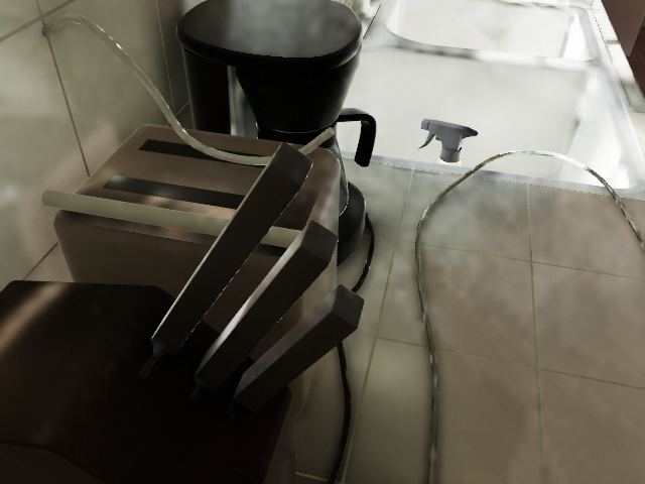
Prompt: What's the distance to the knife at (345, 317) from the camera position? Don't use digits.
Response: Two hundred thirty-seven millimetres.

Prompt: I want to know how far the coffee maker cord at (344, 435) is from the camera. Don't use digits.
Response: Four hundred seventy-eight millimetres.

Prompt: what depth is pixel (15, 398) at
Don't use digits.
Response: Two hundred sixty-three millimetres.

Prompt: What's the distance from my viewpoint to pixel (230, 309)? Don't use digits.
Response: Four hundred six millimetres.

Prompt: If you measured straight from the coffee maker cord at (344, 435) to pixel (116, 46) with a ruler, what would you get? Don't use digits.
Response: Three hundred forty-three millimetres.

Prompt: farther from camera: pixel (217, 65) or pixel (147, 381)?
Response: Pixel (217, 65).

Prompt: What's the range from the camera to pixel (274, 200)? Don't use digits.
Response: Two hundred five millimetres.

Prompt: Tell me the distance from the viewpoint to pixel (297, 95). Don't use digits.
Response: Five hundred twenty millimetres.

